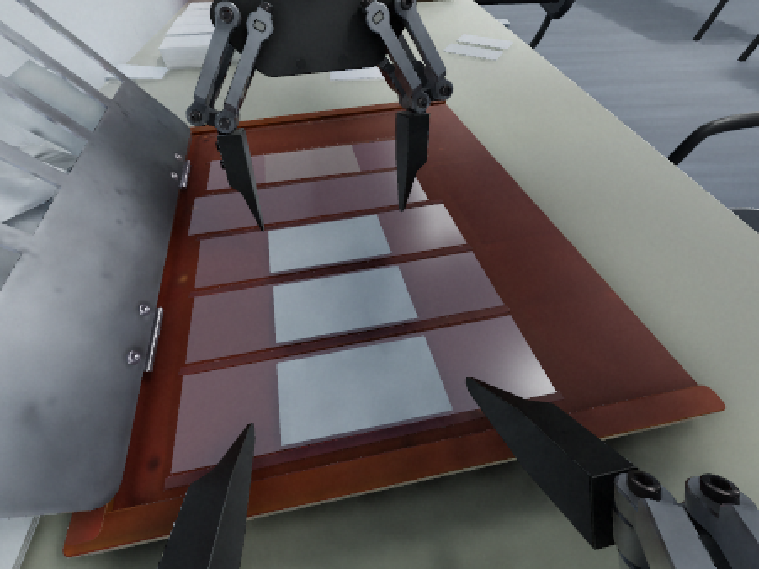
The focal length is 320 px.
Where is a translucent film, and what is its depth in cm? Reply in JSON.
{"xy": [228, 256], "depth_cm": 20.6}
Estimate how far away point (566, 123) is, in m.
0.327
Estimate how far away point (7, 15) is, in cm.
30.4
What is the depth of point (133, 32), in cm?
50.3
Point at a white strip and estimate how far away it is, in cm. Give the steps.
Location: (360, 303)
Edge pixels: (274, 315), (406, 291)
Apparent size = sqrt((406 - 274)^2 + (315 - 291)^2) = 134 px
Physical size ≈ 7.6 cm
Distance = focal length * physical size / apparent size = 320 * 7.6 / 134 = 18.1 cm
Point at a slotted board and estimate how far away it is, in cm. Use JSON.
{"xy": [49, 433], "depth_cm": 11.5}
